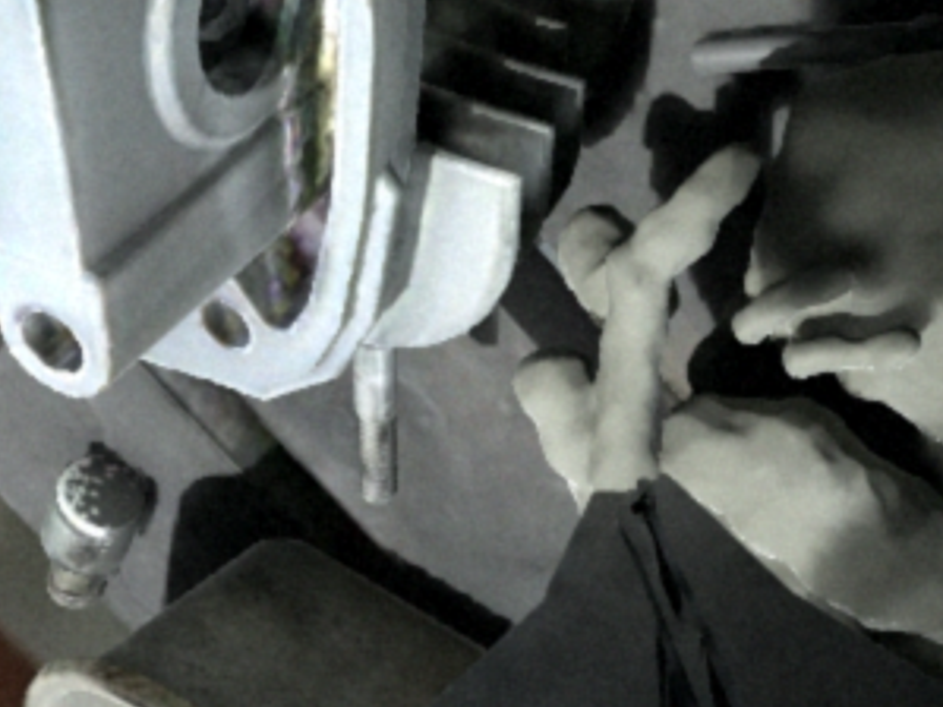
Edge to edge, the short metal cylinder at (111, 509) spans 0.019m.
The short metal cylinder at (111, 509) is at a depth of 0.384m.
